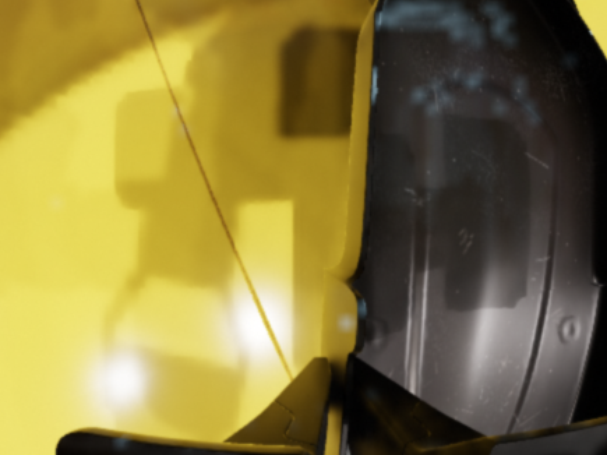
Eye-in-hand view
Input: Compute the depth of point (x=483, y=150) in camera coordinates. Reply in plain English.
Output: Point (x=483, y=150) has a depth from the camera of 135 millimeters.
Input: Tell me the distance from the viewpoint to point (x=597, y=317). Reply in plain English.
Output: Point (x=597, y=317) is at a depth of 132 millimeters.
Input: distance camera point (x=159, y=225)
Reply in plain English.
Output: The distance from the camera to point (x=159, y=225) is 213 millimeters.
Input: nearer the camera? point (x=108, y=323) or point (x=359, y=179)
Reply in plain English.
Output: Checking point (x=108, y=323) against point (x=359, y=179), the one with less depth is point (x=359, y=179).
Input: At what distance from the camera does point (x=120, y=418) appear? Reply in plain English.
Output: The distance between the lens and point (x=120, y=418) is 221 millimeters.
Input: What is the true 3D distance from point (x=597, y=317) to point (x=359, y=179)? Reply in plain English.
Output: Taking depth into account, point (x=597, y=317) and point (x=359, y=179) are 136 millimeters apart.
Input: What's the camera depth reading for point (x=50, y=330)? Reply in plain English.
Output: Point (x=50, y=330) sits 209 millimeters from the camera.
